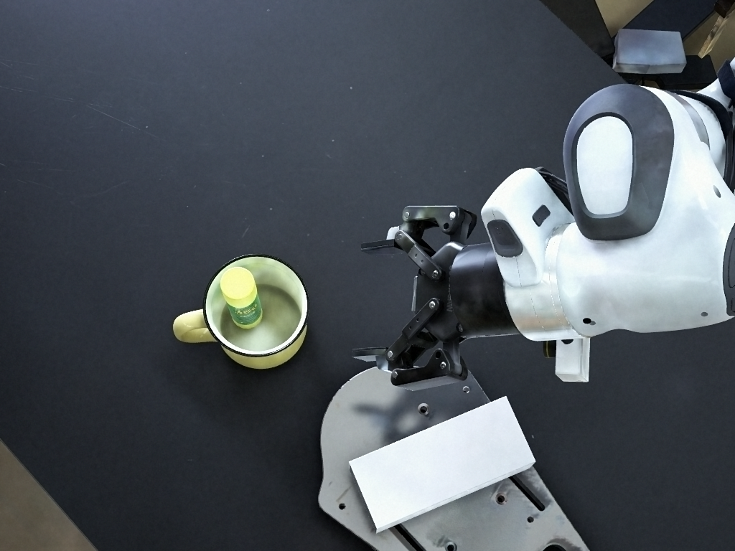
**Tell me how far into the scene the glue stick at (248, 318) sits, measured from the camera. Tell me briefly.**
It's about 1.25 m away.

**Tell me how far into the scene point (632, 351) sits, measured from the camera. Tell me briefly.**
It's about 1.29 m away.

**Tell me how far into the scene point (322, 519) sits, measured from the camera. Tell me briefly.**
It's about 1.25 m away.

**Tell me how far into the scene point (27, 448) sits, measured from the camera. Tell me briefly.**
It's about 1.26 m away.

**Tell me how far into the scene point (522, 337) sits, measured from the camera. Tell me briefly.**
It's about 1.29 m away.

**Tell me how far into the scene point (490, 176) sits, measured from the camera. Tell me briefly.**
It's about 1.34 m away.

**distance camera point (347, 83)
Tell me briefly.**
Approximately 1.36 m.

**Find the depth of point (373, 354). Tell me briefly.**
About 1.11 m from the camera.

